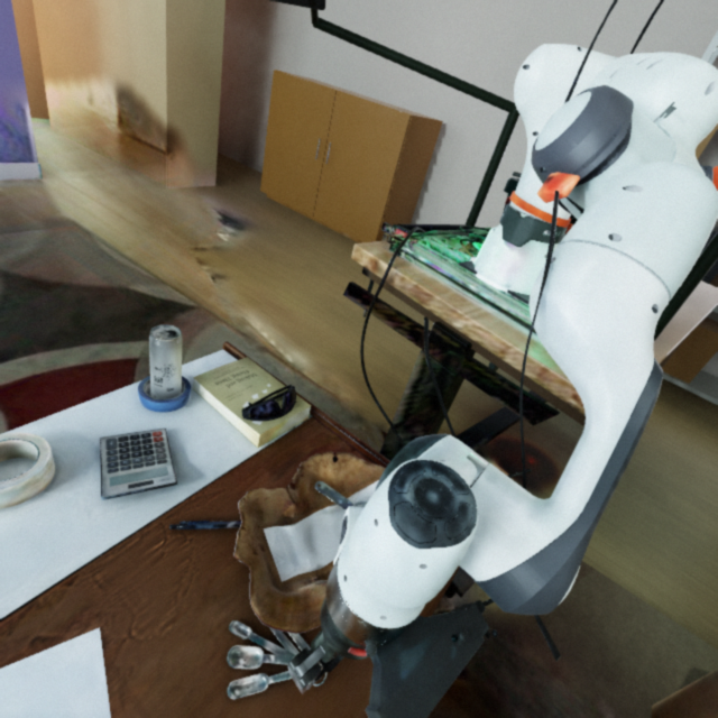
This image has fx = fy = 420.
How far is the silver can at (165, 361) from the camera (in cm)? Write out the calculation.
True size ≈ 14.6 cm
Edge pixels: (165, 324), (165, 399)
Size in the image = 399 − 324 = 75 px
Distance = focal length × true size / size in the image = 420 × 14.6 / 75 = 81.8 cm
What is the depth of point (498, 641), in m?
1.015
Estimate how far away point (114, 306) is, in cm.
172.0
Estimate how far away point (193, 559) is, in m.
0.604
